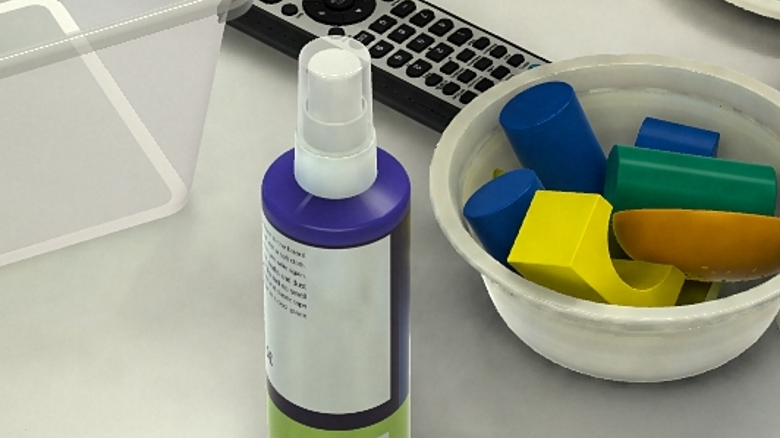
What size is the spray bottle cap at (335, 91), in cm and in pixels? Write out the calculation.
True size ≈ 4.0 cm
Opposite edges: (335, 35), (335, 155)
Size in pixels = 155 − 35 = 120 px
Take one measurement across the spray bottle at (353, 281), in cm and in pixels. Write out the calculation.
True size ≈ 5.0 cm
Opposite edges: (264, 281), (410, 281)
Size in pixels = 410 − 264 = 146 px
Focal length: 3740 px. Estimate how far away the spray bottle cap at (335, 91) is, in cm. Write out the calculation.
Depth = focal length × true size / size in pixels = 3740 × 4.0 / 120 = 124.7 cm
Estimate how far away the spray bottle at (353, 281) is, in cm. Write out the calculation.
Depth = focal length × true size / size in pixels = 3740 × 5.0 / 146 = 128.1 cm
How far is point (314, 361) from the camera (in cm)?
128.1
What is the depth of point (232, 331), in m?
1.413
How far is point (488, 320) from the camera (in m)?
1.412
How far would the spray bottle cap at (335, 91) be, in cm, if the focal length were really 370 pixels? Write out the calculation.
Depth = focal length × true size / size in pixels = 370 × 4.0 / 120 = 12.3 cm
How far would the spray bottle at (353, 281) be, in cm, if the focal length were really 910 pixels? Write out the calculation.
Depth = focal length × true size / size in pixels = 910 × 5.0 / 146 = 31.2 cm
